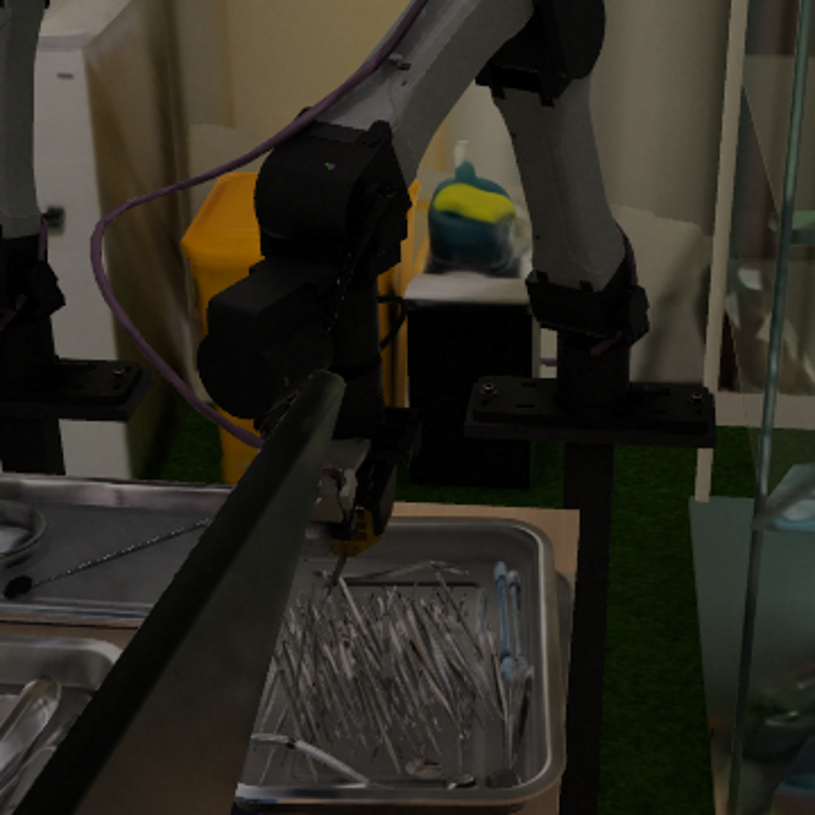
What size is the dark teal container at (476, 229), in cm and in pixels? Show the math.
True size ≈ 21.0 cm
Edges: (472, 149), (472, 278)
Size in pixels = 278 − 149 = 129 px
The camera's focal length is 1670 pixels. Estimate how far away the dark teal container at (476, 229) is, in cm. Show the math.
Depth = focal length × true size ÷ size in pixels = 1670 × 21.0 ÷ 129 = 271.9 cm
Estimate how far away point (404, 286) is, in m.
2.810
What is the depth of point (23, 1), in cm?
132.3
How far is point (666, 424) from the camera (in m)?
1.383
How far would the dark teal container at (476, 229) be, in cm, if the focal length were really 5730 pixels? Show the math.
Depth = focal length × true size ÷ size in pixels = 5730 × 21.0 ÷ 129 = 932.8 cm
